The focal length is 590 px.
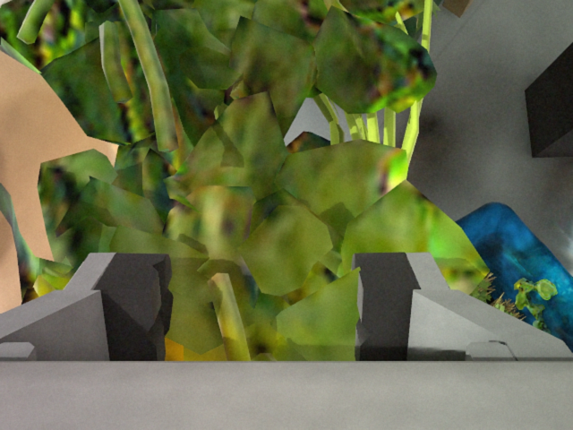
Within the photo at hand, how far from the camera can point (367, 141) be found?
136 millimetres

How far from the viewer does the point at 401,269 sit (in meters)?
0.105

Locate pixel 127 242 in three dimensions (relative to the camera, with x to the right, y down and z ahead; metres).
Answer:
(-0.032, 0.006, 0.120)

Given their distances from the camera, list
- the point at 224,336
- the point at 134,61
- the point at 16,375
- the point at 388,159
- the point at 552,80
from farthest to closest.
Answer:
the point at 552,80 > the point at 134,61 > the point at 388,159 > the point at 224,336 > the point at 16,375

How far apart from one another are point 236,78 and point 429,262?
0.073 metres

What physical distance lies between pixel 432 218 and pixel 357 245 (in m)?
0.017

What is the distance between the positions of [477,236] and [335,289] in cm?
84.5

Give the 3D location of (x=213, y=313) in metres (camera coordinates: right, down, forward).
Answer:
(-0.014, 0.019, 0.116)

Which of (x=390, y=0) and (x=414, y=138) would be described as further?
(x=390, y=0)

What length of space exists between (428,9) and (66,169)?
0.362 feet

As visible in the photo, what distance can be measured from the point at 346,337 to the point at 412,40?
0.272 ft

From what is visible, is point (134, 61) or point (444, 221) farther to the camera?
point (134, 61)

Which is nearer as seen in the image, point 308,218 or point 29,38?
point 308,218

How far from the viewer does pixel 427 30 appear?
17.1 centimetres

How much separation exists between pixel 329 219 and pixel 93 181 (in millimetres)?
56

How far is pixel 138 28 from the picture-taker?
14.1 cm

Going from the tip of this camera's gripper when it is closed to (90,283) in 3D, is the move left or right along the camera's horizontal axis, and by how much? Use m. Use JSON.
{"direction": "left", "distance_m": 0.028}

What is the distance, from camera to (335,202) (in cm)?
13.8

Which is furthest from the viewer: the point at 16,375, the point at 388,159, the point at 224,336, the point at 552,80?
the point at 552,80

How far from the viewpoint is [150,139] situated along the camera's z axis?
0.163 metres

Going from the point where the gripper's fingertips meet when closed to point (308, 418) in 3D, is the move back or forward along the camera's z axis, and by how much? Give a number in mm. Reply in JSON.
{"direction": "back", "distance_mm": 63}

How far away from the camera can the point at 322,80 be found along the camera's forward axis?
0.150 metres

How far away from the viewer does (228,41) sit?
0.165m

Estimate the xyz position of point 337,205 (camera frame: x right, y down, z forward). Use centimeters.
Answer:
(1.2, -0.2, 13.8)

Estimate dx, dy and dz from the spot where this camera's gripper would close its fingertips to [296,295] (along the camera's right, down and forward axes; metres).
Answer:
(0.007, 0.004, 0.009)

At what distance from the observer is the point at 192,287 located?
124 mm

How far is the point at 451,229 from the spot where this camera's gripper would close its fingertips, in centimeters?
4.1
